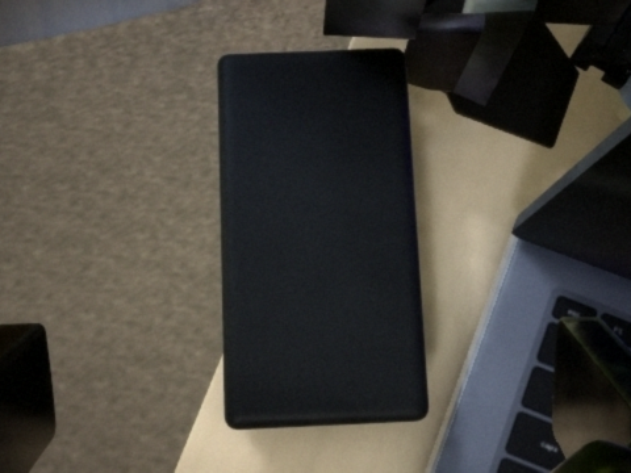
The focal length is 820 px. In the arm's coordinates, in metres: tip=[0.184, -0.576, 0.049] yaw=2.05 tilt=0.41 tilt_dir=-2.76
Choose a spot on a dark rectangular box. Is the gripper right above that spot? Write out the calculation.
Dark rectangular box: at (310, 149)
Where the gripper would land: (303, 362)
Gap right in the picture ≈ 0.003 m
Gap up in the picture ≈ 0.081 m
Picture right, in the arm's axes = (cos(yaw), sin(yaw)) = (cos(2.05), sin(2.05)) = (-0.461, 0.887)
Picture up, in the arm's axes = (-sin(yaw), cos(yaw)) = (-0.887, -0.461)
Move = gap right * picture right + gap up * picture up = 0.003 * (-0.461, 0.887) + 0.081 * (-0.887, -0.461) = (-0.073, -0.035) m
Target = tip + move = (0.184, -0.576) + (-0.073, -0.035) = (0.111, -0.611) m
Distance to move = sqrt((-0.073)^2 + (-0.035)^2) = 0.081 m
Lined up (within 0.02 m)? 0.081 >= 0.02, so no
